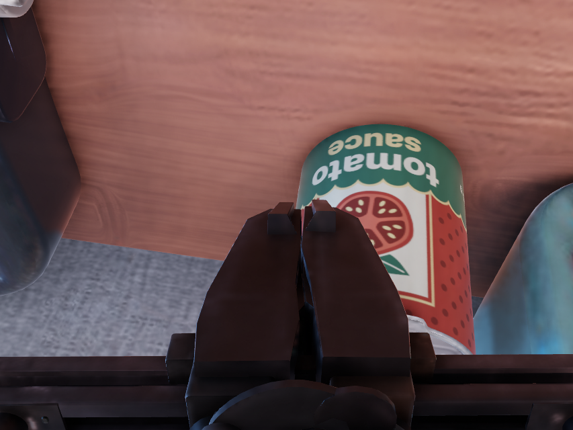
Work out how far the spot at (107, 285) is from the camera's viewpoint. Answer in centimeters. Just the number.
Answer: 29.8
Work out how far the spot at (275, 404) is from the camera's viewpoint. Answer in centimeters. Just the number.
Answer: 8.1
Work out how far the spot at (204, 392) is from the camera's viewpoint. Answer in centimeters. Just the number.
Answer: 9.0
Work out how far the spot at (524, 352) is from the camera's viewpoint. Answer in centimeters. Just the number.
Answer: 19.1
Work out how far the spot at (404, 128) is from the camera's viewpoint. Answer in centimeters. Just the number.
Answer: 21.3
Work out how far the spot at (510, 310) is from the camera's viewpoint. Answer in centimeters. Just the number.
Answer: 21.1
